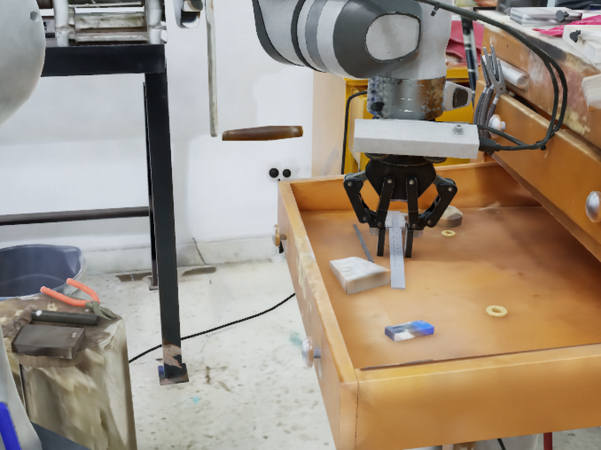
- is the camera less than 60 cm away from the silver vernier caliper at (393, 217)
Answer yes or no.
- No
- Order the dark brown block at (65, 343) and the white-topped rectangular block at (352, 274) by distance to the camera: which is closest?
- The white-topped rectangular block
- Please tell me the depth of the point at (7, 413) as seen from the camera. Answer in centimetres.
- ~54.4 cm
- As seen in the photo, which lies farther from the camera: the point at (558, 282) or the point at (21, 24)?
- The point at (558, 282)
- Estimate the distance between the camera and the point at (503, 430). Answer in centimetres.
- ~66.8 cm
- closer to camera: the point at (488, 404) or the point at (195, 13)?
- The point at (488, 404)
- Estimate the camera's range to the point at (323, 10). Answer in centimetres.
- ~79.3 cm
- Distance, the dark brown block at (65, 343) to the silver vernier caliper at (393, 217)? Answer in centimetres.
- ~58.1 cm
